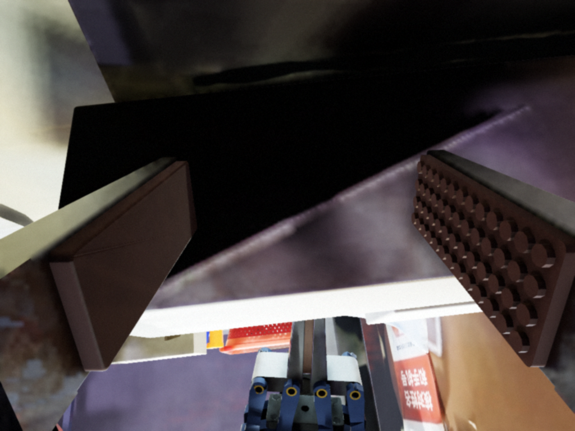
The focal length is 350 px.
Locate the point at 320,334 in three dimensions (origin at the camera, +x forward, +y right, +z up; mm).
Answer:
(188, 18, -64)

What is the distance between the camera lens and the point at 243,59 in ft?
0.379

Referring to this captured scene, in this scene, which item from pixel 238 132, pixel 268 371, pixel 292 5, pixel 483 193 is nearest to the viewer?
pixel 483 193

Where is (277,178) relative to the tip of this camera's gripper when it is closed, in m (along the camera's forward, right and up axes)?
(0.011, -0.008, 0.004)

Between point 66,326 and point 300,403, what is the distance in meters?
0.203

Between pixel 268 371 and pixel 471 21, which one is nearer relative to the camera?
pixel 471 21

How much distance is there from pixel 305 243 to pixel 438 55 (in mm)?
84

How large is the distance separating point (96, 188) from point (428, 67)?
4.90 inches

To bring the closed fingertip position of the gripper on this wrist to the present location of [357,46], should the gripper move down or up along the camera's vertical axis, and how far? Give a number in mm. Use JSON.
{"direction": "up", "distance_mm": 48}

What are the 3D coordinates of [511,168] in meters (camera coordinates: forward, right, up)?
(0.112, 0.072, 0.015)

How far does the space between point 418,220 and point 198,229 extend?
0.209 ft

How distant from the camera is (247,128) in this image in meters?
0.120

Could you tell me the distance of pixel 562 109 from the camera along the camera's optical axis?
0.120 metres

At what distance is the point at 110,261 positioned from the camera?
0.053m

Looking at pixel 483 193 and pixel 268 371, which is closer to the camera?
pixel 483 193

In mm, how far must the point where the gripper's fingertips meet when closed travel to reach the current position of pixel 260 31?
50

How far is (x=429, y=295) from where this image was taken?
0.132 m

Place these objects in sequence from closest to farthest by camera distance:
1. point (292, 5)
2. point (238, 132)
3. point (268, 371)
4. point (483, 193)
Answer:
point (483, 193), point (292, 5), point (238, 132), point (268, 371)

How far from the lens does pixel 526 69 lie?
127mm

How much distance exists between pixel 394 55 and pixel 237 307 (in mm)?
101

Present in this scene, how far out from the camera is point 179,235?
3.34 inches

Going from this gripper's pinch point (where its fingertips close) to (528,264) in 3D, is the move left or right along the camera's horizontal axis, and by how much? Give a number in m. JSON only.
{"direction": "right", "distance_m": 0.030}

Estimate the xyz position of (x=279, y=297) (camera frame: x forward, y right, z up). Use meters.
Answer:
(0.099, -0.002, -0.024)

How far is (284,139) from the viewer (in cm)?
11.8

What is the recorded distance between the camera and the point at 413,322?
0.447 m

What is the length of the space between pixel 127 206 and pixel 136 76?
7.7 centimetres

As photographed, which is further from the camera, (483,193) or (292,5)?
(292,5)
